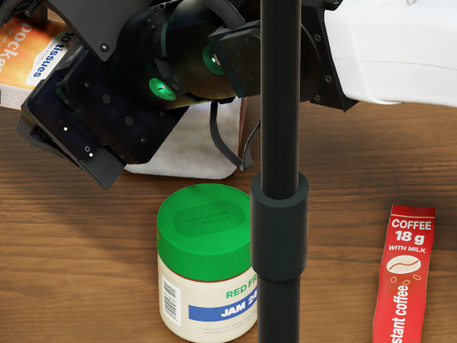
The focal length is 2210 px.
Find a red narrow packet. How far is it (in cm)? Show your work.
Location: (403, 263)
Edge pixels: (379, 272), (427, 278)
Size in the image = sqrt((427 - 379)^2 + (278 - 272)^2) = 48 px
True size: about 3.3 cm
Depth = focal length * true size / size in the image = 2210 * 3.3 / 48 = 151.9 cm
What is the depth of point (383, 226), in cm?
153.0
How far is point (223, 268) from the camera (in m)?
1.393
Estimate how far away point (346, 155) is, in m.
1.584
